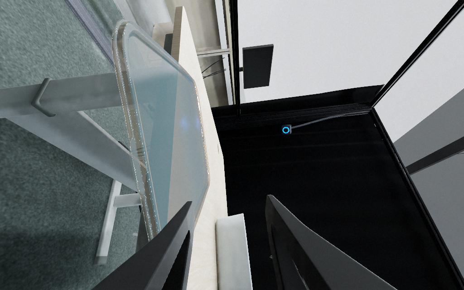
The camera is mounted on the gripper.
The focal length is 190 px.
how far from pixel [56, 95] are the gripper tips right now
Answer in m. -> around 0.42 metres
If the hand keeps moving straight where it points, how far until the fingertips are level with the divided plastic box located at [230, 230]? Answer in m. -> around 0.25 metres
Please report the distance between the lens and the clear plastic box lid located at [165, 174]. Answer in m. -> around 0.20 metres
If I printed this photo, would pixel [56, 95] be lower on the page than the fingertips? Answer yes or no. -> no
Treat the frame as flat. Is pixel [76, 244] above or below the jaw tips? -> below
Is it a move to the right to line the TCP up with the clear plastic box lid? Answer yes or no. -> no
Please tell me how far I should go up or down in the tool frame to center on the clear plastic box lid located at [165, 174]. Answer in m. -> 0.04 metres down
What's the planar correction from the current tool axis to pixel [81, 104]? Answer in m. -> 0.27 metres to the left, 0.02 metres down
